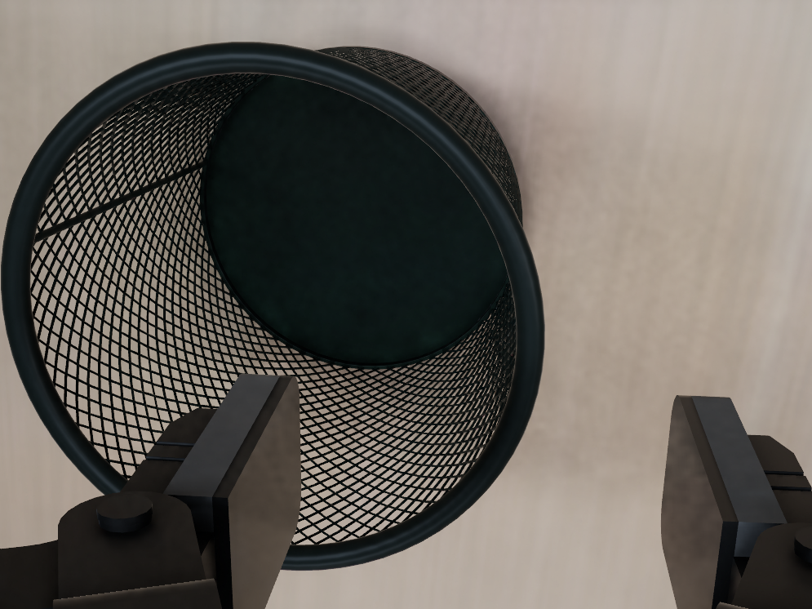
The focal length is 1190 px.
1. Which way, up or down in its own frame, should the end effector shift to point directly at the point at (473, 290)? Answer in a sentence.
To aim directly at the point at (473, 290), the end effector must shift, in its own frame, down.
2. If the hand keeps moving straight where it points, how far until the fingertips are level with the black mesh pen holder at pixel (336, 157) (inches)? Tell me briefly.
5.8 in or so.
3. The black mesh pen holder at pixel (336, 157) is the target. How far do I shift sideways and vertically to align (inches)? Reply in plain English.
1.6 in to the left and 0.4 in up in the end effector's frame.
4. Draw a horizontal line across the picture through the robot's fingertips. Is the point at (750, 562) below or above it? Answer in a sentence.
The point at (750, 562) appears below the robot's fingertips in the picture.
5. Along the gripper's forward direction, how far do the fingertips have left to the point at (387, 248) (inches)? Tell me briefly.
5.8 in ahead.
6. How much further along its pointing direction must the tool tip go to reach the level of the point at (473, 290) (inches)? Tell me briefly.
5.7 in in the pointing direction.
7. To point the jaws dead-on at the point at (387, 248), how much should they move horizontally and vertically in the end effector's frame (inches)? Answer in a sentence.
To line the gripper up with the point at (387, 248) in its own frame, it should move 1.1 in to the left and 0.4 in down.
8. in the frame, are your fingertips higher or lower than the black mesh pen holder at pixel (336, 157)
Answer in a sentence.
The fingertips are lower in the frame.
